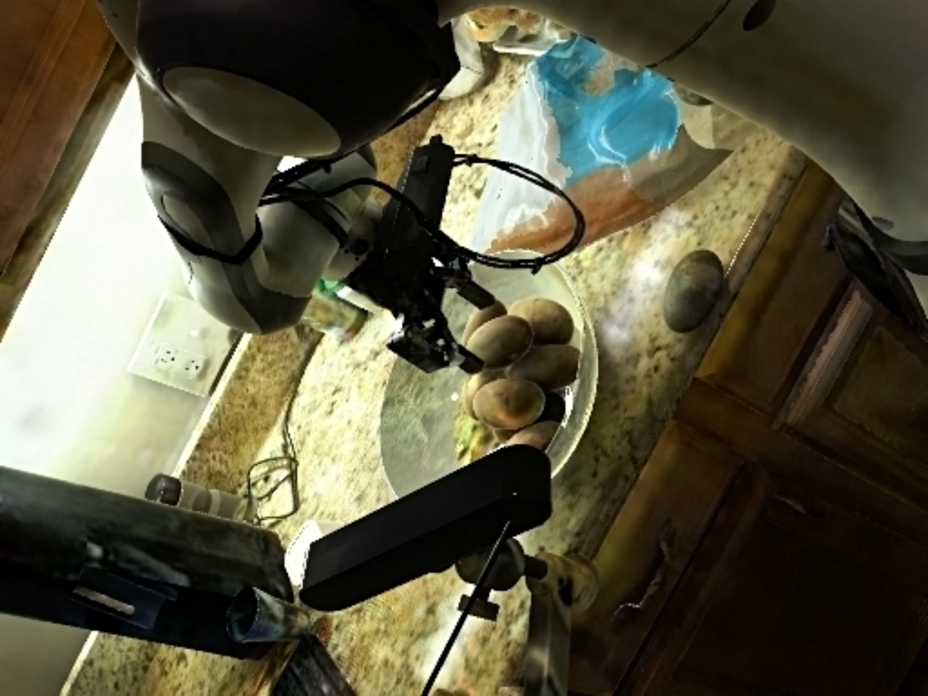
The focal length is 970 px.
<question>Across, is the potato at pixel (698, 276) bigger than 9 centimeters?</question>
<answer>no</answer>
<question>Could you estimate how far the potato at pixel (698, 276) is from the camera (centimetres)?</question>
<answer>88.6</answer>
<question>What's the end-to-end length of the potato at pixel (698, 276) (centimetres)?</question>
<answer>8.2</answer>
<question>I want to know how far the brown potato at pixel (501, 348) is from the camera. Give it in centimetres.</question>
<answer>95.7</answer>
